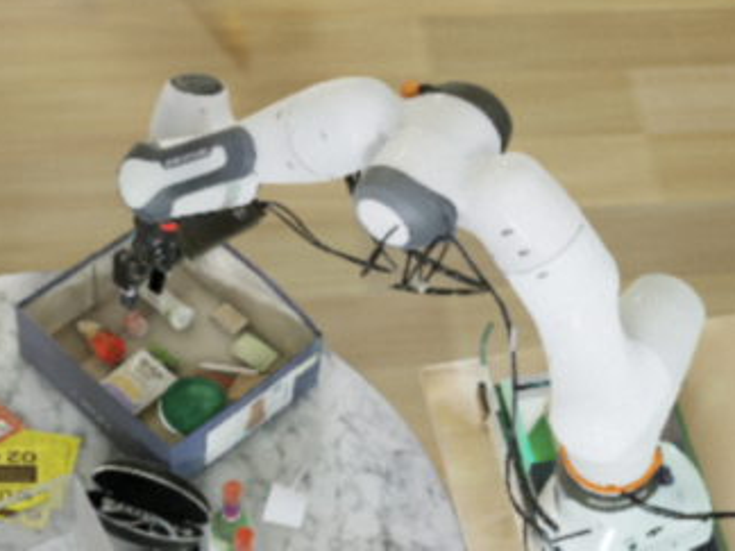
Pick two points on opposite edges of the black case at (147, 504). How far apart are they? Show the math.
Physical size: about 10.1 cm
Opposite edges: (132, 543), (163, 467)
Apparent size = sqrt((163 - 132)^2 + (543 - 467)^2) = 82 px
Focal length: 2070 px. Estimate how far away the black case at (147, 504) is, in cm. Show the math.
Distance from the camera = focal length * physical size / apparent size = 2070 * 10.1 / 82 = 255.0 cm
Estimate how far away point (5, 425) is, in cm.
272.6
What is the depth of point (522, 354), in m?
2.85
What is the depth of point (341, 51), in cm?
424.1
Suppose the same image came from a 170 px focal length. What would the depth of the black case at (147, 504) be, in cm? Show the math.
Distance from the camera = focal length * physical size / apparent size = 170 * 10.1 / 82 = 20.9 cm
